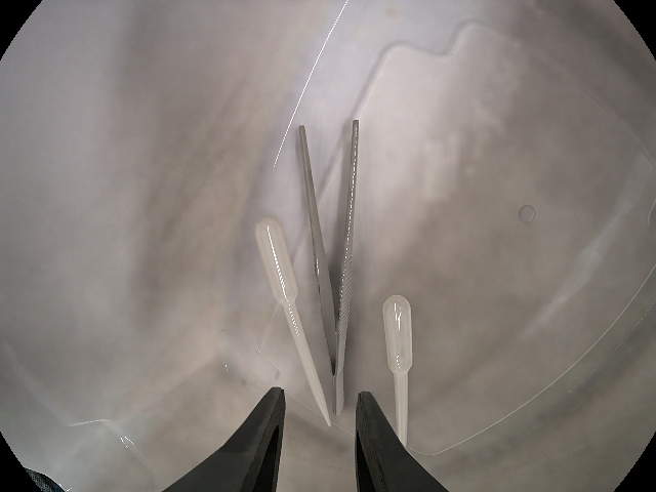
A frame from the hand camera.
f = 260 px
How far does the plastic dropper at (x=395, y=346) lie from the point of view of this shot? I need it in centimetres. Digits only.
9.1
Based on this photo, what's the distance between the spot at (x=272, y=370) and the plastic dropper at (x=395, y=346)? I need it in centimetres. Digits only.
9.7
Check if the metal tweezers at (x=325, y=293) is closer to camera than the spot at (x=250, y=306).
yes
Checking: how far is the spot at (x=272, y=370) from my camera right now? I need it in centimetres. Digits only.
15.3
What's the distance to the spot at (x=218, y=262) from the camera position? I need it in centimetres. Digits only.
11.4
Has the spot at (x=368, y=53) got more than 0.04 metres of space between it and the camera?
yes
